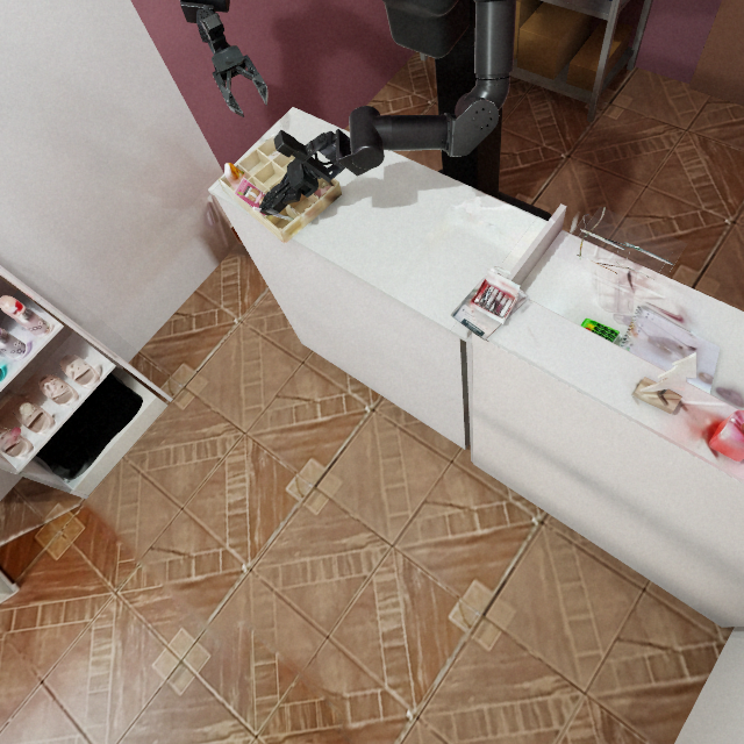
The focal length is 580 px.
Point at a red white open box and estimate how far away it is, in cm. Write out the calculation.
Position in the image: (513, 290)
Edges: (486, 314), (506, 277)
Size in the image = √((506 − 486)² + (314 − 277)²) = 42 px
Real size ≈ 8.9 cm
Distance from the camera = focal length × real size / size in the image = 580 × 8.9 / 42 = 122.9 cm
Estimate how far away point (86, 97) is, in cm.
191.8
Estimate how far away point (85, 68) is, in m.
1.87
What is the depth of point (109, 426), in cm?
236.2
